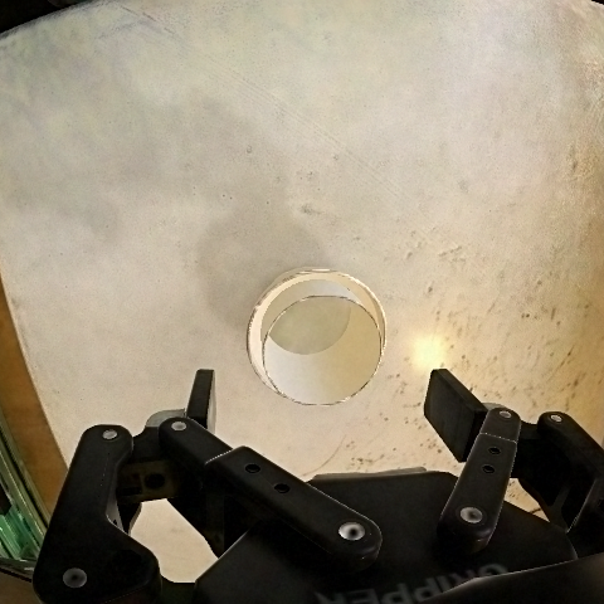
Q: With respect to the TCP, which is closer, the spot at pixel column 580, row 253 or the white cap located at column 313, row 308?
A: the spot at pixel column 580, row 253
B: the white cap located at column 313, row 308
A: B: the white cap located at column 313, row 308
Q: I need to know whether the spot at pixel column 595, row 357 is less than 70 cm from the hand's fingertips.
A: Yes
B: No
A: A: Yes
Q: In this camera frame, is the spot at pixel column 535, row 281 above or below where the gripper is pointing, i.e. should it move up or down?
A: up
B: down
A: A: up
Q: What is the depth gap between the gripper fingertips and the spot at pixel column 535, row 281, along the approach direction only?
A: 13.0 cm
B: 8.4 cm
A: B: 8.4 cm
Q: Which way is the spot at pixel column 535, row 281, left or right of the gripper jaws?
A: right
B: left
A: A: right
